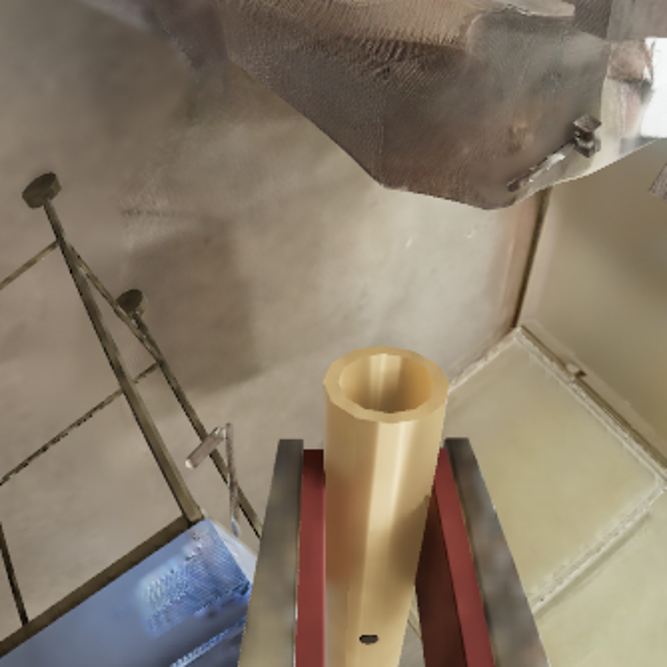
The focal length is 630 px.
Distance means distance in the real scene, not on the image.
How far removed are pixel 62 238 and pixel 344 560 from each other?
79.6cm

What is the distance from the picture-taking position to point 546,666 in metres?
0.054

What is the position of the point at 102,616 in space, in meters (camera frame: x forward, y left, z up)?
(0.435, 0.182, -0.219)

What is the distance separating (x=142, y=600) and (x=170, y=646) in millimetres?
47

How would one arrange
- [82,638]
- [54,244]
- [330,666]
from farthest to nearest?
[54,244]
[82,638]
[330,666]

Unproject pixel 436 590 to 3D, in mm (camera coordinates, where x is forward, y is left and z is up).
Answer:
(74, -13, -32)

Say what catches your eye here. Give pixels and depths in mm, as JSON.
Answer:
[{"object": "metal stand", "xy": [128, 310], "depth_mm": 1098}]

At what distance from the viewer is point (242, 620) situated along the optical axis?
393 millimetres

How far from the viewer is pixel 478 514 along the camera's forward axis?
0.242 ft

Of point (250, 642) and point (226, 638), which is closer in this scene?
point (250, 642)

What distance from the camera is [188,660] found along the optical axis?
1.255 feet

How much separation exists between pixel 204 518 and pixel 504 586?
0.444 meters

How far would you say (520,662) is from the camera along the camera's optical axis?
0.054m

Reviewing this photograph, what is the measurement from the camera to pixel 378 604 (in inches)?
3.49

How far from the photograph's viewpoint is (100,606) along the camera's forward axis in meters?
0.441

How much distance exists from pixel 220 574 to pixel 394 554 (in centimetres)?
39.3

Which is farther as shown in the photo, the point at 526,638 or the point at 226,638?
the point at 226,638

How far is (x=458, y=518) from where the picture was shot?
0.243ft
